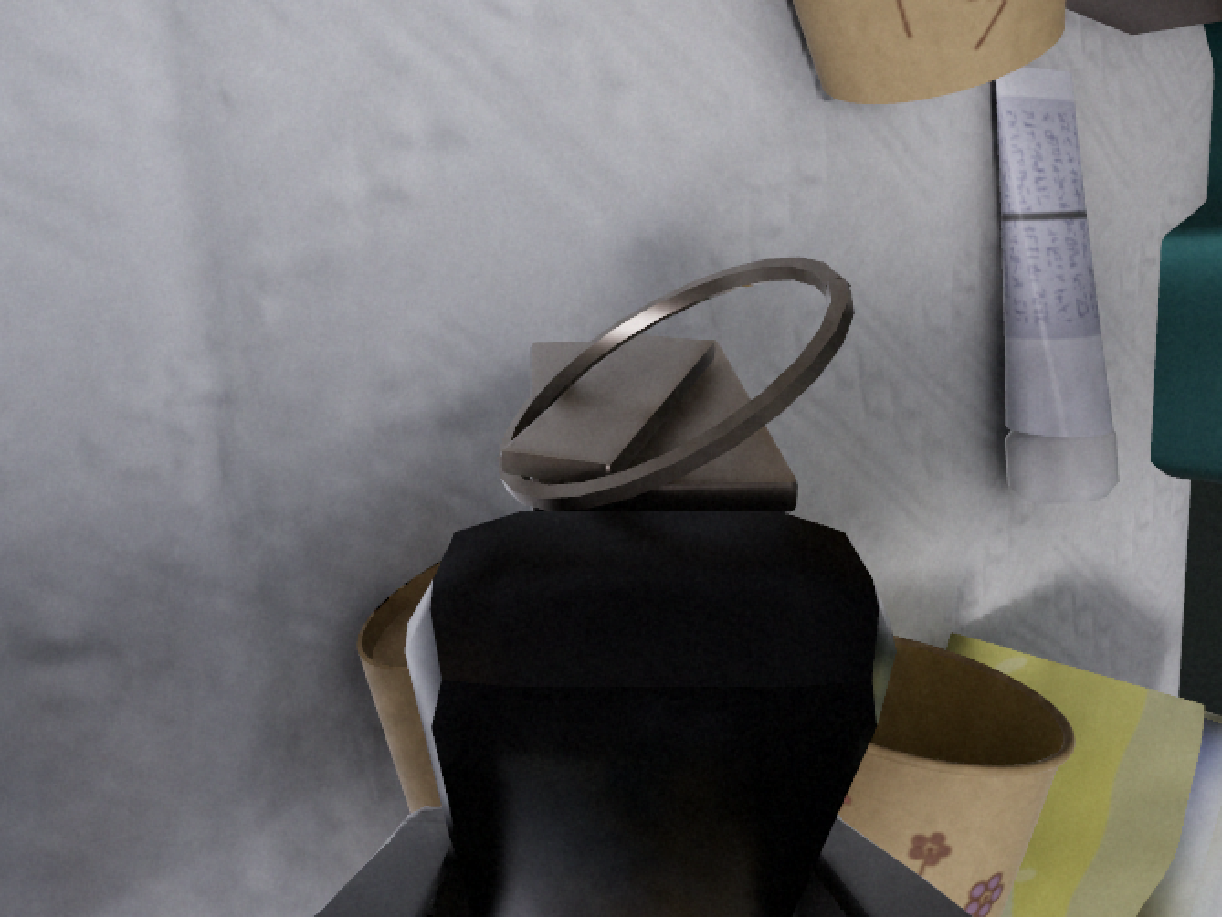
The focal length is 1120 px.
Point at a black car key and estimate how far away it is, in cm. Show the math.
Pixel: (581, 704)
Edge pixels: (407, 664), (884, 604)
Size in the image = sqrt((884 - 407)**2 + (664 - 604)**2) = 481 px
Real size ~ 2.8 cm
Distance = focal length * real size / size in the image = 1120 * 2.8 / 481 = 6.5 cm
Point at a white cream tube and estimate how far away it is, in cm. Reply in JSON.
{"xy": [1045, 311], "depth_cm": 30.0}
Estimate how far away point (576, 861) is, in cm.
7.6
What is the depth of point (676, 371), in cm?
9.0
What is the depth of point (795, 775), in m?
0.066
